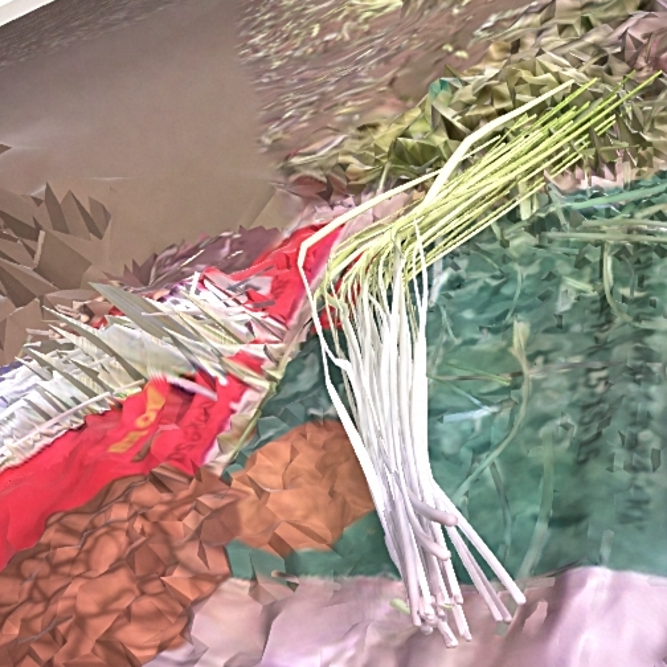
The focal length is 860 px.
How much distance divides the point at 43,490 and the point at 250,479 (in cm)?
18.4

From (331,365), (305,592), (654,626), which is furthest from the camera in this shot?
(331,365)

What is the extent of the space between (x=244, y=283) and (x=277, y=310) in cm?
8.7

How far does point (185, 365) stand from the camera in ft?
2.167

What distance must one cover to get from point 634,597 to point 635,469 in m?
0.082

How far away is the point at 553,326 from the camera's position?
0.571 meters

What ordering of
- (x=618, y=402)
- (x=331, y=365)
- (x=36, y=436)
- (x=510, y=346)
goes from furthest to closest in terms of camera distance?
(x=36, y=436) > (x=331, y=365) > (x=510, y=346) > (x=618, y=402)

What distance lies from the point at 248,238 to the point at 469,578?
1.851 ft

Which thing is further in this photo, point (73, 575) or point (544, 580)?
point (73, 575)

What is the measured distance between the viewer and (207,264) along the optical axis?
896 millimetres

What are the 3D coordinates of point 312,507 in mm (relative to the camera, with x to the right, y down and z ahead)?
(-12, 101, 496)

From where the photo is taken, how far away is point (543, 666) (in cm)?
34.5

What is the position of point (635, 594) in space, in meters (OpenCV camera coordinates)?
(0.128, 0.111, 0.366)

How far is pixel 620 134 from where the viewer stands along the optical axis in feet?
2.326

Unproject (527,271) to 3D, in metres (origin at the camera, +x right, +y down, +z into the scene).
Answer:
(0.138, -0.043, 0.639)

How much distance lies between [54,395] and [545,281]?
1.213ft

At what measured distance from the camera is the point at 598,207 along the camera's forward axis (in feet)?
2.203

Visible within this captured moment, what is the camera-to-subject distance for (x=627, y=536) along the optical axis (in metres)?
0.396

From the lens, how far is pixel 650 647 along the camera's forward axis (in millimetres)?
347

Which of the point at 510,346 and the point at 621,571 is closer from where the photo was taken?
the point at 621,571

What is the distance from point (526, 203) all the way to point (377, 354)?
0.775 feet

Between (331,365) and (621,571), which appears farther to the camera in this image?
(331,365)

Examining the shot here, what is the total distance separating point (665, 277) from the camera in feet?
1.865
